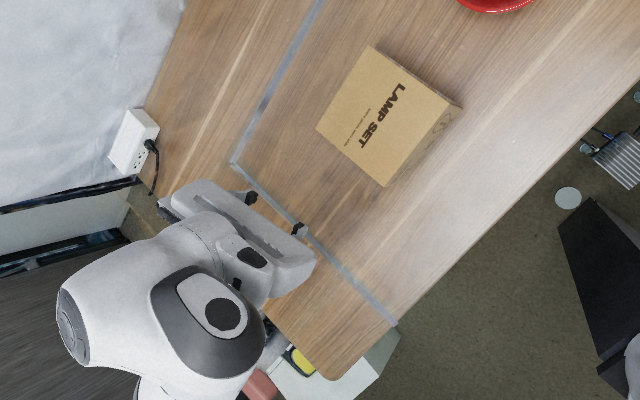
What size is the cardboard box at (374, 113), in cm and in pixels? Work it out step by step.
Actual span ≈ 16.8 cm
Edges: (339, 89), (427, 150)
Span in pixels = sqrt((427 - 339)^2 + (150 - 89)^2) = 107 px
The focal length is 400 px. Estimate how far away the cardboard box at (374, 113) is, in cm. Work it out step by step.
Depth = focal length * actual span / span in pixels = 400 * 16.8 / 107 = 62.8 cm
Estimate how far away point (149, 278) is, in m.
0.354
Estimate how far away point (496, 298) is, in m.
1.479
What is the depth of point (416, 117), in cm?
56.8
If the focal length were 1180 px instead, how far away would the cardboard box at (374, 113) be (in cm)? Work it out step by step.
Depth = focal length * actual span / span in pixels = 1180 * 16.8 / 107 = 185.3 cm
